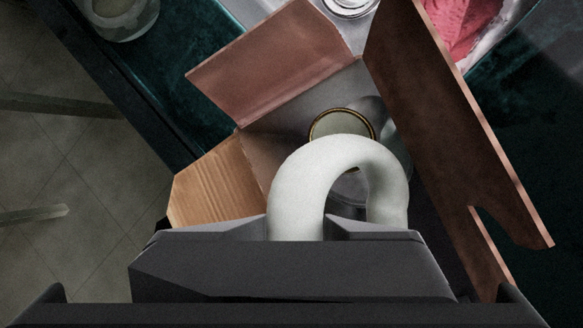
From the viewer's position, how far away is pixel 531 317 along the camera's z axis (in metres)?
0.068

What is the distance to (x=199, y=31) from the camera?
48.4 centimetres

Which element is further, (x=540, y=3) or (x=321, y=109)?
(x=540, y=3)

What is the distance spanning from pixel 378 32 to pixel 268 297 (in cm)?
13.3

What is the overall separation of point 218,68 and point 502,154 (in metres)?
0.137

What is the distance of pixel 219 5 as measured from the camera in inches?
18.64

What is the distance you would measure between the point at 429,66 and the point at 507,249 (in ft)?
1.019

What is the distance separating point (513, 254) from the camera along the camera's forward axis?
37.4 cm

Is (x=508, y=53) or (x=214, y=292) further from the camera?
(x=508, y=53)

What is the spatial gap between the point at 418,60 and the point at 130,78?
0.447 meters

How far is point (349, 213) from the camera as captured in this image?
372 mm

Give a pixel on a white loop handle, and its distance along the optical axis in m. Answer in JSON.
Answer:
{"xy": [340, 154], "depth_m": 0.155}

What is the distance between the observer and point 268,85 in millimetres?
215

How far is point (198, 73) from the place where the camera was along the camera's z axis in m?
0.200

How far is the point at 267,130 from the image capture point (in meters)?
0.273

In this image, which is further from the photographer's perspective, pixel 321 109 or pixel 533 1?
pixel 533 1

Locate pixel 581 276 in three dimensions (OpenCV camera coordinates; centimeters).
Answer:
(27.4, 10.5, 35.4)

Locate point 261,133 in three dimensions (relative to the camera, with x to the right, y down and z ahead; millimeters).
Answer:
(-21, -21, 270)
